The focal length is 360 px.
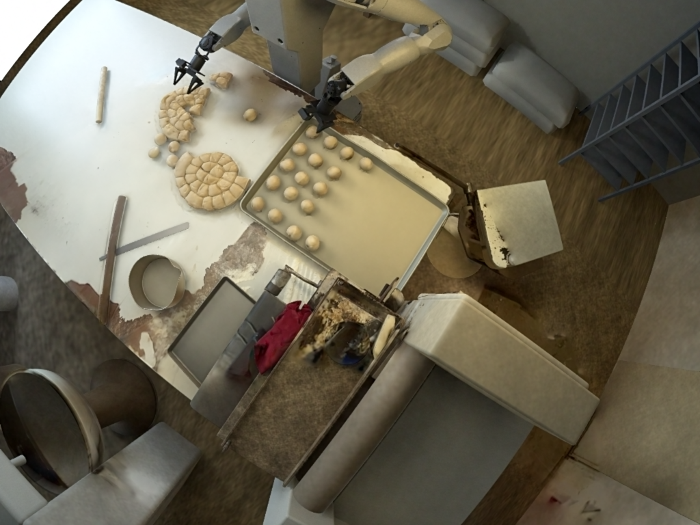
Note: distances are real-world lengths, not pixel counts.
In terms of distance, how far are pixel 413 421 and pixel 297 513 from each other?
488 mm

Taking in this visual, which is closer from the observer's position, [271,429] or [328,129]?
[271,429]

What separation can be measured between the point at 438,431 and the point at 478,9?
2721 millimetres

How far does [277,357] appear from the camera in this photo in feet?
3.47

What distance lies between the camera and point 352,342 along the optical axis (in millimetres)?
1070

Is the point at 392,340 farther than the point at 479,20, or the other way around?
the point at 479,20

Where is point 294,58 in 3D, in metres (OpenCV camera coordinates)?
(-0.225, -0.826, 1.275)

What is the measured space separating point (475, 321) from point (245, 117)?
1140 millimetres

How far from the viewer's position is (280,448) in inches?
40.14

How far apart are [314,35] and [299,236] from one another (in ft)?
2.64

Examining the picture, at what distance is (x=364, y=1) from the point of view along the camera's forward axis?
0.90 metres

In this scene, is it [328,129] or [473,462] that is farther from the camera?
[328,129]

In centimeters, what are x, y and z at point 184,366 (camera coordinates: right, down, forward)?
(-58.0, 36.2, 112.5)

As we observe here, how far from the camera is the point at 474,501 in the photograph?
3.566ft

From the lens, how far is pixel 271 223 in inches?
51.11

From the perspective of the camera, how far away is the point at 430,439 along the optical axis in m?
1.10

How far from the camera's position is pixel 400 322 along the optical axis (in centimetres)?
106.6
